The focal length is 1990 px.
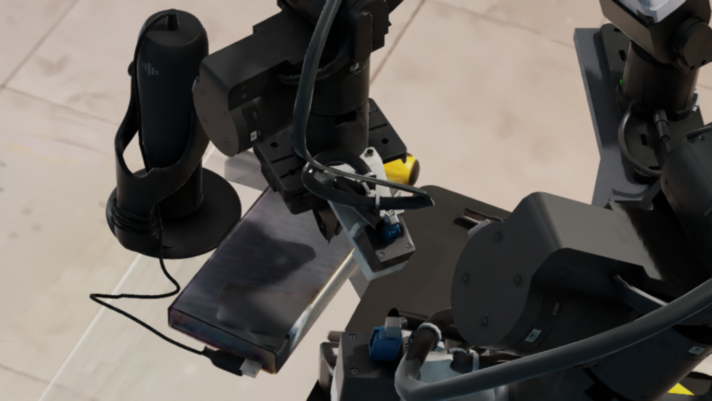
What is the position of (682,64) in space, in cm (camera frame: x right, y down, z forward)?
(27.0, -11.2, 164.3)

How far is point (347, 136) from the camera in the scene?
4.712ft

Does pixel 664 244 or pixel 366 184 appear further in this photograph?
pixel 366 184

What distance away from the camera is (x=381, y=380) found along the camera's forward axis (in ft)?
3.055

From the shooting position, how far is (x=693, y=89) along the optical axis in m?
1.705

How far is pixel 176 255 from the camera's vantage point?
1586 millimetres

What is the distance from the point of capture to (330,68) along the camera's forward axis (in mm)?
1351

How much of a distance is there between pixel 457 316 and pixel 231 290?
65.2cm

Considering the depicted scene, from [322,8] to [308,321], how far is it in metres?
0.297

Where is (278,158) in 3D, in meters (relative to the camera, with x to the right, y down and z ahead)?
(-0.057, -0.031, 1.467)

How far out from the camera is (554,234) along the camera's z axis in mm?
856

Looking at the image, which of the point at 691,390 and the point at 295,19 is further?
the point at 691,390

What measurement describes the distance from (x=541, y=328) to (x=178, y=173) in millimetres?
708

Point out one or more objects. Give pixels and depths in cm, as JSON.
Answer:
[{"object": "black usb cable", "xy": [234, 365], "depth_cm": 150.2}, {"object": "black stand", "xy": [128, 206], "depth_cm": 156.0}]

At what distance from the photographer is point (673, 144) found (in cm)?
168.8

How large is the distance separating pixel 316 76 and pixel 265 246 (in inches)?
9.77

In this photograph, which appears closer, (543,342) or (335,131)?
(543,342)

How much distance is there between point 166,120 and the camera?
1522 mm
